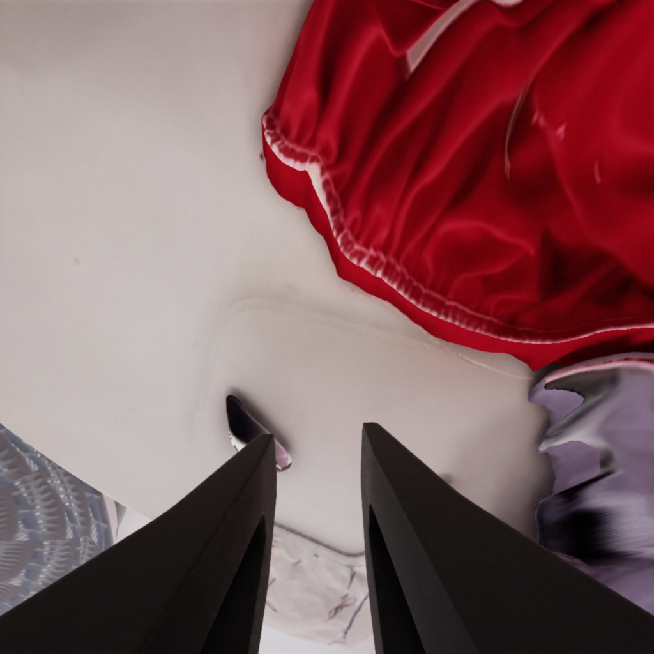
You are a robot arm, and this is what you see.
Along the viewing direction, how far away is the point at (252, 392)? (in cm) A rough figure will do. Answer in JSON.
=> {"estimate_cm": 18}
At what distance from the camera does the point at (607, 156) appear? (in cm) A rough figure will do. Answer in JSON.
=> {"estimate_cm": 14}
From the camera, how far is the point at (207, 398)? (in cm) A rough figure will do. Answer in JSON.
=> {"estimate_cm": 18}
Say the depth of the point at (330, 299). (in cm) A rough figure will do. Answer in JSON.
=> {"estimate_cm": 17}
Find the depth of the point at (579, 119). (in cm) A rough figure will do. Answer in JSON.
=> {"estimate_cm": 13}
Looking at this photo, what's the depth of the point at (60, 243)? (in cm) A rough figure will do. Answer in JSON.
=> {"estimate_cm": 15}
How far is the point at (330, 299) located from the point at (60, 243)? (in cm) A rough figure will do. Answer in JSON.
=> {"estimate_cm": 11}
